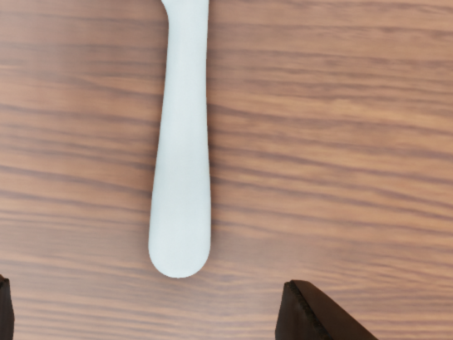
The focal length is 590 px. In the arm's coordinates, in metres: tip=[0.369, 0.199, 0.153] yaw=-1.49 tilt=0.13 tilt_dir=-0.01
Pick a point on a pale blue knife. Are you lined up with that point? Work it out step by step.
Pale blue knife: pixel (181, 255)
Where the gripper would land: (145, 118)
Gap right in the picture: about 0.014 m
Gap up in the picture: about -0.047 m
Picture right, in the arm's axes = (cos(yaw), sin(yaw)) = (cos(-1.49), sin(-1.49)) = (0.081, -0.997)
Picture up, in the arm's axes = (-sin(yaw), cos(yaw)) = (0.997, 0.081)
Move = gap right * picture right + gap up * picture up = 0.014 * (0.081, -0.997) + (-0.047) * (0.997, 0.081) = (-0.046, -0.018) m
Target = tip + move = (0.369, 0.199) + (-0.046, -0.018) = (0.323, 0.181) m
Distance to move = sqrt((-0.046)^2 + (-0.018)^2) = 0.049 m
Lined up (within 0.02 m)? 0.049 >= 0.02, so no
